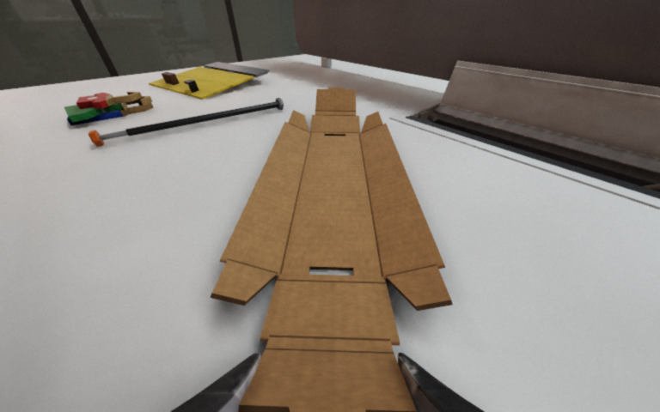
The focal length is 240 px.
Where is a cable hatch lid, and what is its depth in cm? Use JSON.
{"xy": [531, 106], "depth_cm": 26.7}
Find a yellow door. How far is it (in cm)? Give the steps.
Location: (198, 83)
Opposite edges: (166, 89), (266, 69)
Apparent size = sqrt((266 - 166)^2 + (89 - 69)^2) = 102 px
Physical size: about 16.8 cm
Distance from the camera = focal length * physical size / apparent size = 240 * 16.8 / 102 = 39.5 cm
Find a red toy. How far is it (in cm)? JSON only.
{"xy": [108, 98], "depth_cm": 28.1}
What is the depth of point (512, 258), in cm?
12.8
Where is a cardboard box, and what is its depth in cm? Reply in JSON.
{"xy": [326, 345], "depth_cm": 8.6}
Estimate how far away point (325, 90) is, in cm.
26.8
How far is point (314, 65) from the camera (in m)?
0.561
